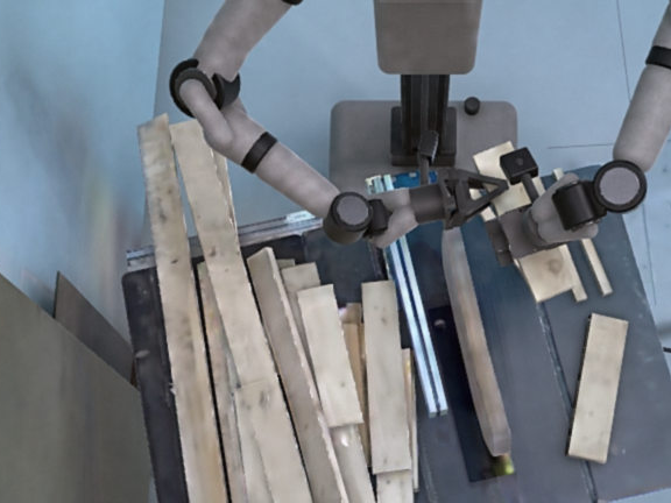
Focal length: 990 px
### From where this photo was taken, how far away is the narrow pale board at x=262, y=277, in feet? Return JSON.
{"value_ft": 5.7}

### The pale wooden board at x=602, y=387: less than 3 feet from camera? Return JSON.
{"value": false}

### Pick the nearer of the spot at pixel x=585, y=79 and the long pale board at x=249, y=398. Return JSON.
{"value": "long pale board at x=249, y=398"}

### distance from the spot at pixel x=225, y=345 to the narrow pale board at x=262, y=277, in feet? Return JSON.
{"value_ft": 0.4}

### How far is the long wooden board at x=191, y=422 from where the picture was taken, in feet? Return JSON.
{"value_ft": 5.5}

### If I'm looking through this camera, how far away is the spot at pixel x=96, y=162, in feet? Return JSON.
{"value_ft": 7.4}

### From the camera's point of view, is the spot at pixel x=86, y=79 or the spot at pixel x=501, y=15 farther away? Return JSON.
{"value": "spot at pixel x=501, y=15"}

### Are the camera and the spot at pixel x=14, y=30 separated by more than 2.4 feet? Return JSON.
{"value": true}

